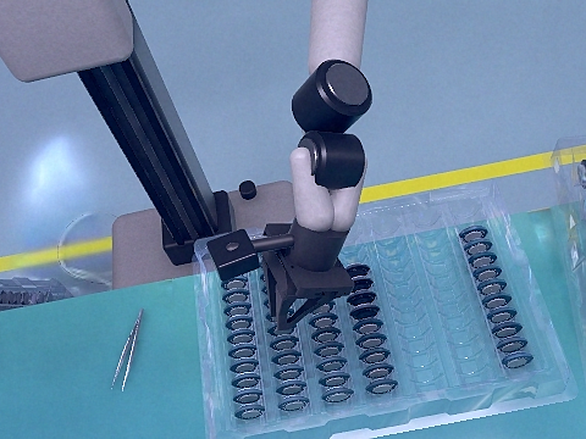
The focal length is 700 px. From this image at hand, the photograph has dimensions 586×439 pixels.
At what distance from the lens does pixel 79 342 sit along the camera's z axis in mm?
962

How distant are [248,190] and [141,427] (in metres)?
0.845

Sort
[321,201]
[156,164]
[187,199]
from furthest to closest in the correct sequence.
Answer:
1. [187,199]
2. [156,164]
3. [321,201]

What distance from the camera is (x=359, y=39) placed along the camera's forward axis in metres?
0.717

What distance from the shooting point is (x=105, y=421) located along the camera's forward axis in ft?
2.941

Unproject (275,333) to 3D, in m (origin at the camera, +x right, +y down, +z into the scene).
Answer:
(-0.023, 0.147, 0.903)

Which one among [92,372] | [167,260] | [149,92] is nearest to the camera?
[92,372]

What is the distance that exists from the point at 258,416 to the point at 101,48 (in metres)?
0.509

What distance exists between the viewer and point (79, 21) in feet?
2.828

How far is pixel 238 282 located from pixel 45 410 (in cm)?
30.4

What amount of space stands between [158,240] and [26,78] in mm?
770

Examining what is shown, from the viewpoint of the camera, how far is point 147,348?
3.091 ft

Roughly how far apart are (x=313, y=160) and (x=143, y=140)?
635 millimetres

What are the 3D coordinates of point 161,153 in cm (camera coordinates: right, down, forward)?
(-24.3, -12.3, 129.3)

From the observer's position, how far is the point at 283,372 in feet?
2.827

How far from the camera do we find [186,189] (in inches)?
54.02

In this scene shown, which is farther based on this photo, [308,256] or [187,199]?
[187,199]

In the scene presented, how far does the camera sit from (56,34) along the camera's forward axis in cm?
87.3

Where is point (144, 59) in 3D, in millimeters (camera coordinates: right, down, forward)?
(-244, -264, 1148)

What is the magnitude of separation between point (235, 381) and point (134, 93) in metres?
0.539

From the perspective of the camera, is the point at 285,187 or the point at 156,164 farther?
the point at 285,187

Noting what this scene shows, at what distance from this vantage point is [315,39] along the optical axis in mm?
714

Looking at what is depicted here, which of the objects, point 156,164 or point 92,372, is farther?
point 156,164
